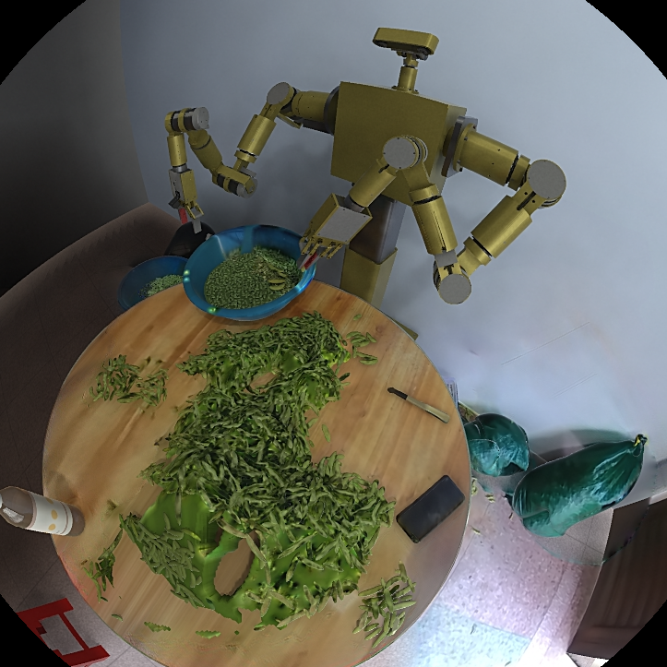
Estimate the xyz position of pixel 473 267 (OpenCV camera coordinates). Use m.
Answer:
(0.318, -0.150, 0.595)

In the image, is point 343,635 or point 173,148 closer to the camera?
point 343,635

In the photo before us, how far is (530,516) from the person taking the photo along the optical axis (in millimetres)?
1053

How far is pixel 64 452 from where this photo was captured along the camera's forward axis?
0.490 m

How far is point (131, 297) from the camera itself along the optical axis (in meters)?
1.107

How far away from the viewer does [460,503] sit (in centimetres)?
53.9

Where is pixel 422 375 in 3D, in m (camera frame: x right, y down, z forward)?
(0.243, 0.112, 0.756)

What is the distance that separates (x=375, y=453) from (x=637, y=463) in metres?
1.408

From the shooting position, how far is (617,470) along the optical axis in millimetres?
774

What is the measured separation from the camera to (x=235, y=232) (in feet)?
2.886

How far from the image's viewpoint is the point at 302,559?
41.1 centimetres

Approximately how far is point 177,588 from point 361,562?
15.04 inches

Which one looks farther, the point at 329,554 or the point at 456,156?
the point at 456,156

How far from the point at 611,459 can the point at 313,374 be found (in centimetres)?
146.6

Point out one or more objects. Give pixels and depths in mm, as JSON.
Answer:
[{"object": "large green sack", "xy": [561, 500], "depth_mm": 898}, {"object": "black phone", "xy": [431, 514], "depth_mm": 523}, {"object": "small green sack", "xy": [486, 433], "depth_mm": 1264}, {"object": "plastic drink bottle", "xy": [72, 517], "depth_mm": 364}]

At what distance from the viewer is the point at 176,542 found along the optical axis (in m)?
0.378

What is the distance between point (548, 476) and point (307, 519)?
4.057 feet

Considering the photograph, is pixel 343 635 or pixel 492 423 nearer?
pixel 343 635
